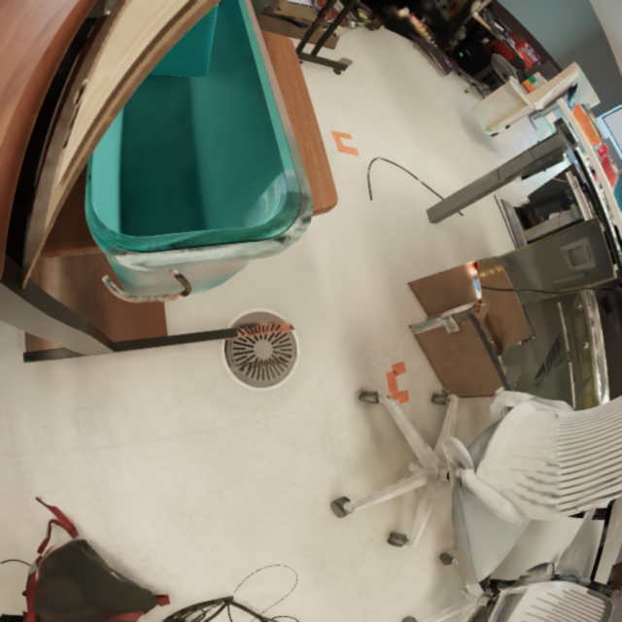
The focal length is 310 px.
Q: Guess how far the spot at (527, 429) is from the lens. Tell me briefly.
A: Maybe 0.578 meters.
Q: What's the depth of the spot at (291, 139) in this frame? Tell me briefly.
A: Maybe 0.163 meters.
Q: I need the depth offset of the open carton located at (466, 302) relative to the wooden board located at (125, 56), please. Tell me briefly.
A: The open carton located at (466, 302) sits 1.016 meters further back.
